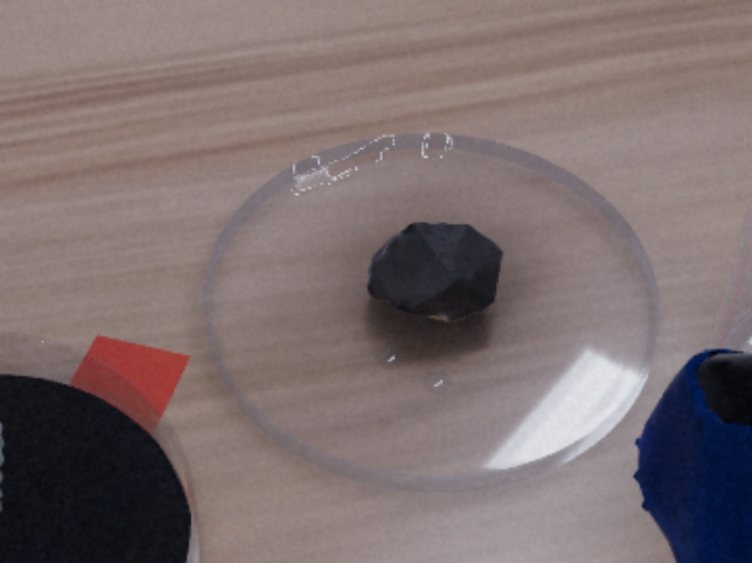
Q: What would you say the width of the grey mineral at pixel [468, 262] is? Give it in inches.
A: around 1.0 inches
